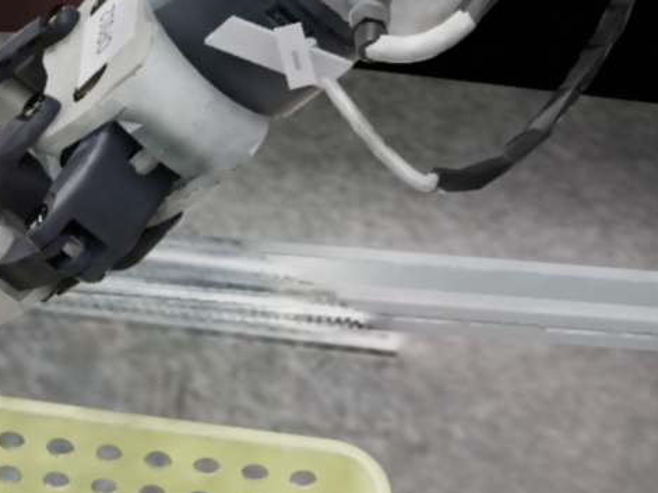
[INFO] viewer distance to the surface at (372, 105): 1.74 metres
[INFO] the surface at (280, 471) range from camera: 0.55 metres
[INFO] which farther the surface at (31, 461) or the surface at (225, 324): the surface at (225, 324)
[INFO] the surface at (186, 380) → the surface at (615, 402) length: 0.36 metres
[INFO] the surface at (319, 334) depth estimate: 1.53 metres
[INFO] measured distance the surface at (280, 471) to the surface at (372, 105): 1.22 metres
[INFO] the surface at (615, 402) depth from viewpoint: 1.53 metres
